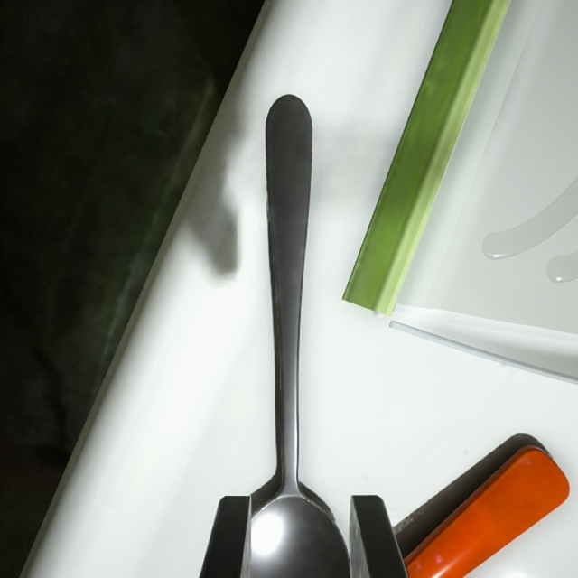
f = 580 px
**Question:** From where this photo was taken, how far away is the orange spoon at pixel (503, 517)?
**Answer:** Looks like 18.4 centimetres.

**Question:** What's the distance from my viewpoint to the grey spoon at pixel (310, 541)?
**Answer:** Approximately 19.0 centimetres.

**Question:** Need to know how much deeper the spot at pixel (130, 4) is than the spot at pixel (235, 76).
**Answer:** About 87.9 centimetres.

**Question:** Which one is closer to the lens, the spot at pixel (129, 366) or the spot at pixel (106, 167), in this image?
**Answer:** Going with the spot at pixel (129, 366).

